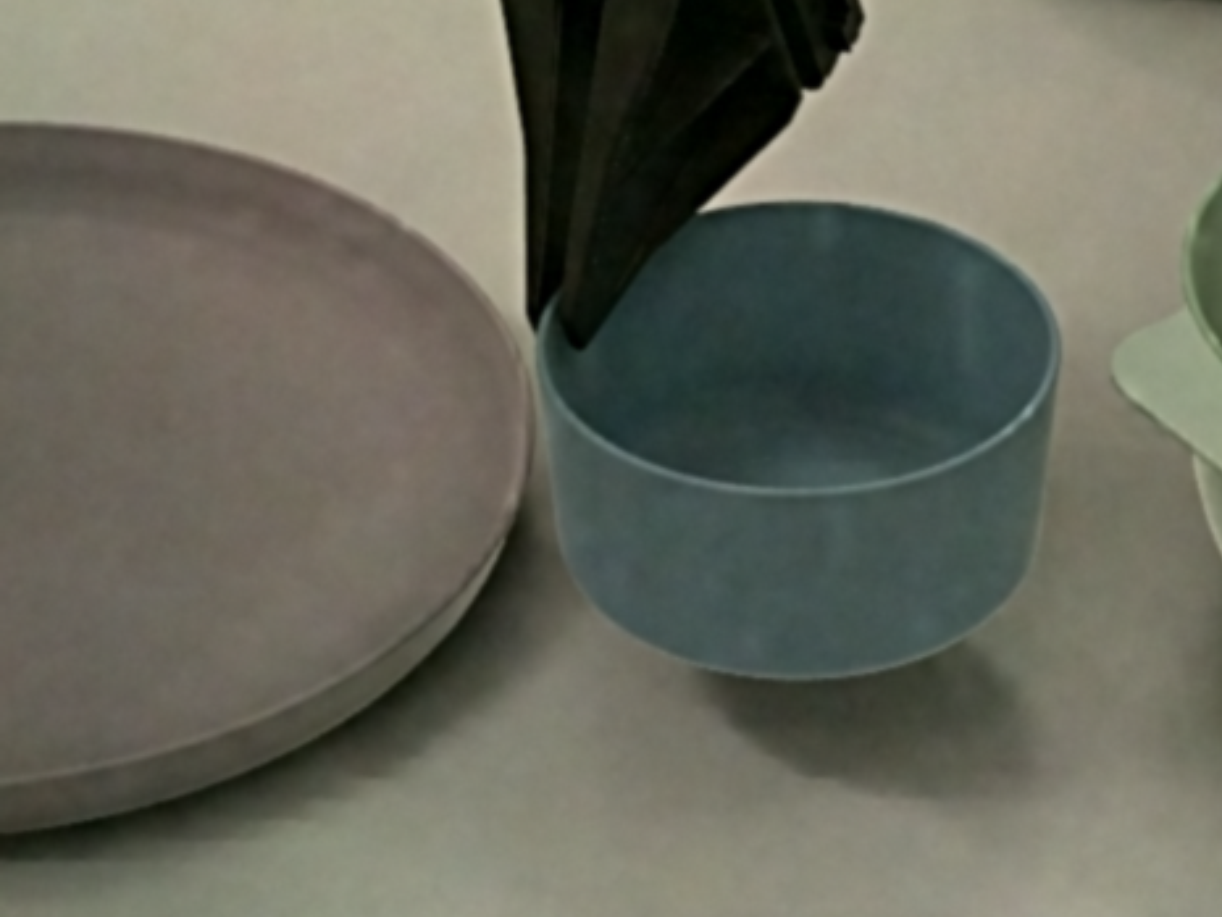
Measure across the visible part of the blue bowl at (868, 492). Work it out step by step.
Actual span ≈ 10.7 cm
Edges: (546, 438), (1050, 438)
Span in the image = 1050 - 546 = 504 px
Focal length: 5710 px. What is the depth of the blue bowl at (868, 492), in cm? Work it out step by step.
Depth = focal length × actual span / span in the image = 5710 × 10.7 / 504 = 121.2 cm
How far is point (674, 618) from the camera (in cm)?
121.1
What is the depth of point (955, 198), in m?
1.446
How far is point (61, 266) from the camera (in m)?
1.402
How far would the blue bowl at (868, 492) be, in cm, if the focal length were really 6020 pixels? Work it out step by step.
Depth = focal length × actual span / span in the image = 6020 × 10.7 / 504 = 127.8 cm
